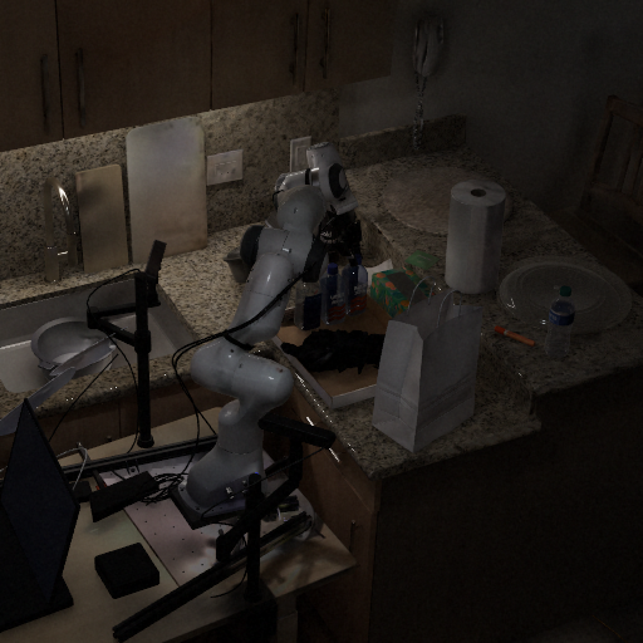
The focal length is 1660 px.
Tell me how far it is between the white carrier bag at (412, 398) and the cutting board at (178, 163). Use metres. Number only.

1.1

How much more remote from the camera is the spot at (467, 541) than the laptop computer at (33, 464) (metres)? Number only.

0.6

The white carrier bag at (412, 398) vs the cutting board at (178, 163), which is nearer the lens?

white carrier bag

